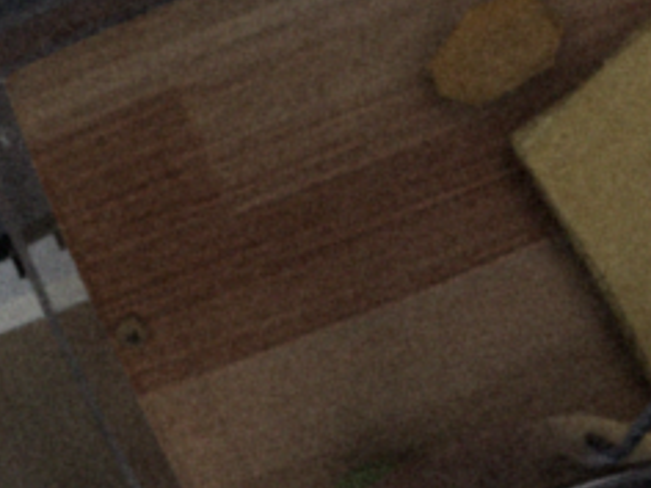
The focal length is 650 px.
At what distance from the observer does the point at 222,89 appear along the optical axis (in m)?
0.134

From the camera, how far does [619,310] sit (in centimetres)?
14.7

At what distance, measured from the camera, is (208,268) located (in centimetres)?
14.0

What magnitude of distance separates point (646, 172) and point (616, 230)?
16mm

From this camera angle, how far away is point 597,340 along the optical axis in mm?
156

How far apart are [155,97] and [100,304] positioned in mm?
47

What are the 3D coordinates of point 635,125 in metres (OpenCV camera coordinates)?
(0.072, -0.027, 0.137)

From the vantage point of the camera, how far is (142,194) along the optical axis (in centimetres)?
13.6

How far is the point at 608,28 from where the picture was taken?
142mm

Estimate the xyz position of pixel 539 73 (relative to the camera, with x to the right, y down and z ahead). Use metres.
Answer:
(0.048, -0.038, 0.137)

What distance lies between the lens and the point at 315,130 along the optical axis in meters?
0.138

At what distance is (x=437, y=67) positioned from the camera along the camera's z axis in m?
0.134

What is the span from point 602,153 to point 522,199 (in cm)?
2.2

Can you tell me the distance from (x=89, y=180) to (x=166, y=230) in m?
0.020

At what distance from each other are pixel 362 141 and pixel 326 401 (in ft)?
0.196

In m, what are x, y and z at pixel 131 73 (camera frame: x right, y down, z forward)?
(-0.041, -0.036, 0.131)

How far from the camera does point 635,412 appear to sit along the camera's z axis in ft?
0.530
